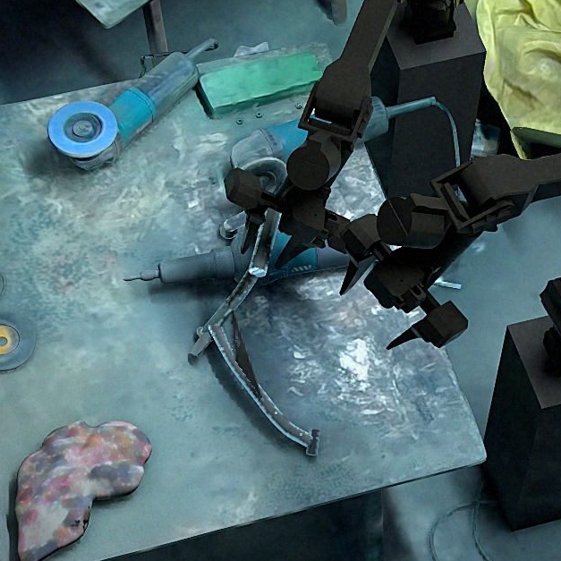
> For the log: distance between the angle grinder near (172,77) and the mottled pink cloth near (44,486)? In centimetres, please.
69
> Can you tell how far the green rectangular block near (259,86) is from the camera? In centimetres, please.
300
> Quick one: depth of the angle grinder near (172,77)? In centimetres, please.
296
